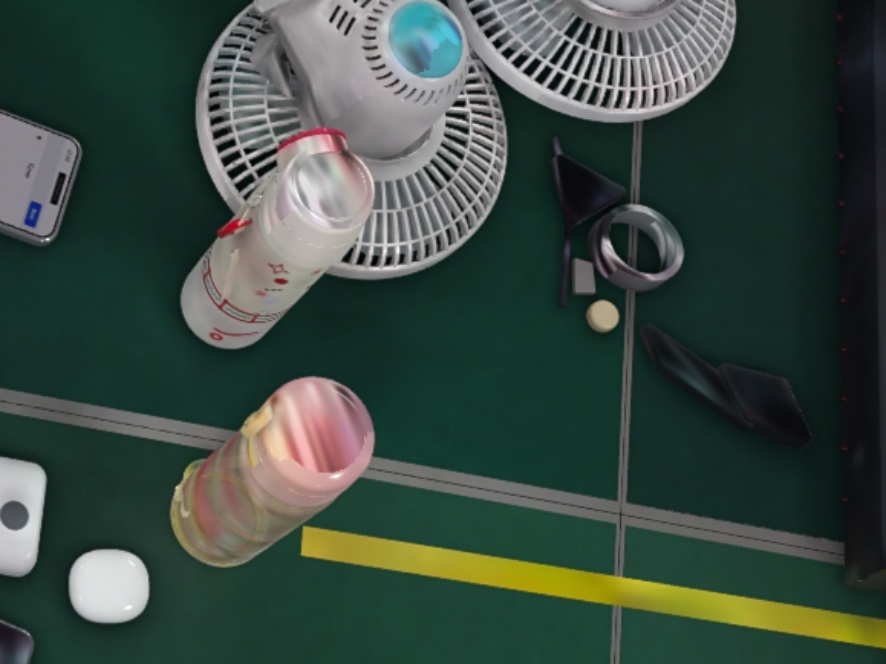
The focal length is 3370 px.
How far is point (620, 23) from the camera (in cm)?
237.2
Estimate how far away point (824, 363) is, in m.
2.410
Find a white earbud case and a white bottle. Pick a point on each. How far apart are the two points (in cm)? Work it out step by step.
White earbud case: at (114, 583), depth ≈ 215.5 cm
White bottle: at (288, 257), depth ≈ 210.4 cm
Gap in the image plane ≈ 23.7 cm
Depth gap = 215.5 − 210.4 = 5.1 cm
Total distance = √(gap in the image plane² + depth gap²) = √(23.7² + 5.1²) = 24.2 cm
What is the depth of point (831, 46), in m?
2.504
